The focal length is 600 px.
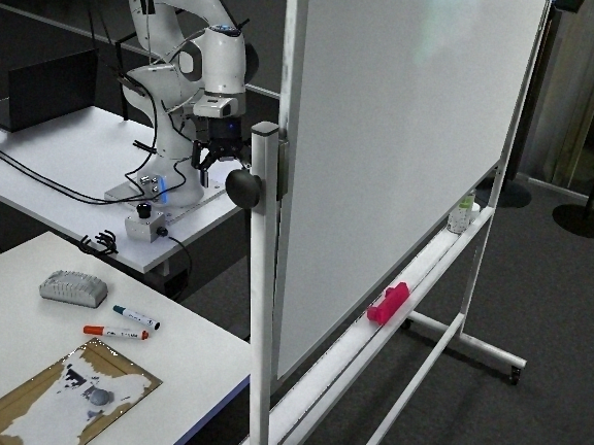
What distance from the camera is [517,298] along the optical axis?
2.671 metres

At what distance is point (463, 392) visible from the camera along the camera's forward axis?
219.4 cm

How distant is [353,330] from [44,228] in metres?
1.990

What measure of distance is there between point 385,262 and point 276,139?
0.624 metres

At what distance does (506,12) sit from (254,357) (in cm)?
96.4

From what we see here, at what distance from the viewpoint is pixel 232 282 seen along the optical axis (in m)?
2.670

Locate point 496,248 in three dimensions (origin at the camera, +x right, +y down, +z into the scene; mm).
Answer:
(1007, 133, 2993)

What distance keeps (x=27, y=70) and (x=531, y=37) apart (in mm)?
1549

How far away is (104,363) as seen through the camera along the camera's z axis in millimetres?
1273

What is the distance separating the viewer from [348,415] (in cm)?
208.9

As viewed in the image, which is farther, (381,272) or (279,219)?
(381,272)

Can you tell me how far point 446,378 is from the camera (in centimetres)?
225.0

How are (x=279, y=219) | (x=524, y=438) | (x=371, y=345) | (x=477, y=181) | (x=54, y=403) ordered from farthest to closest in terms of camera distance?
(x=524, y=438) → (x=477, y=181) → (x=371, y=345) → (x=54, y=403) → (x=279, y=219)

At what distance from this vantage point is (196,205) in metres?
1.750

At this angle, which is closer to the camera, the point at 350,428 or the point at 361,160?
the point at 361,160

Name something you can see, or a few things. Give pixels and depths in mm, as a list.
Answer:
- emergency stop box [140, 223]: 1585 mm
- brown board [62, 395]: 1200 mm
- grey whiteboard eraser [93, 292]: 1404 mm
- pink-red holder [386, 308]: 1489 mm
- laptop [30, 96]: 2065 mm

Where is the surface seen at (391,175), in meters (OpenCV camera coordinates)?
(0.178, -0.088, 1.128)

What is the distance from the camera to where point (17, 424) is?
3.738 ft
